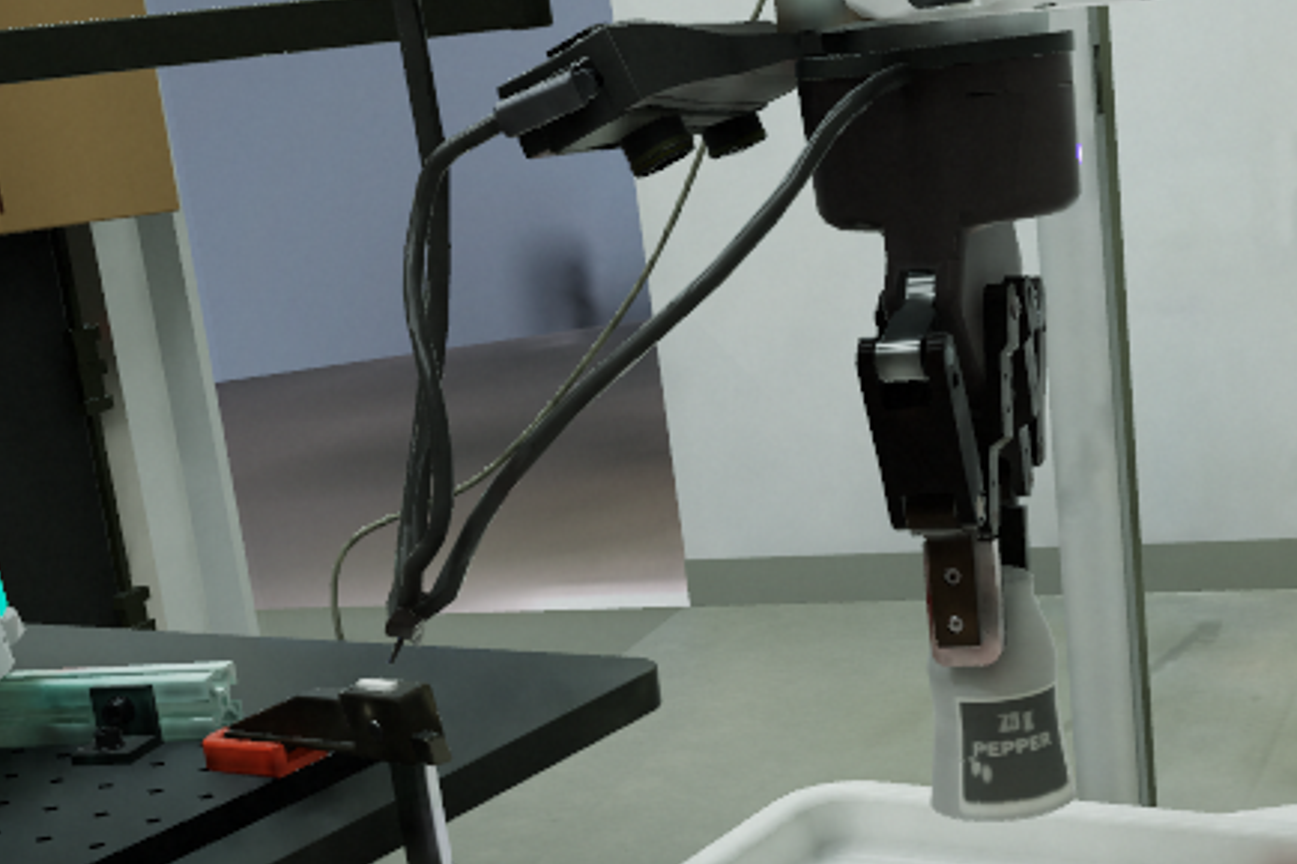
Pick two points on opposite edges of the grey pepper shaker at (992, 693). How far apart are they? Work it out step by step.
Actual size ≈ 3.7 cm
Edge pixels: (932, 695), (1057, 692)
Size in pixels = √((1057 - 932)² + (695 - 692)²) = 125 px
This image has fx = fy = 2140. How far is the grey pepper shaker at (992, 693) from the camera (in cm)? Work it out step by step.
Depth = focal length · actual size / size in pixels = 2140 · 3.7 / 125 = 63.3 cm
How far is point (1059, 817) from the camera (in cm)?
79.6
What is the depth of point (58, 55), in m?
1.120
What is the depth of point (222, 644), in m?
1.036
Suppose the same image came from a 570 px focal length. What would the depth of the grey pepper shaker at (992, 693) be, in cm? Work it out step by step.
Depth = focal length · actual size / size in pixels = 570 · 3.7 / 125 = 16.9 cm
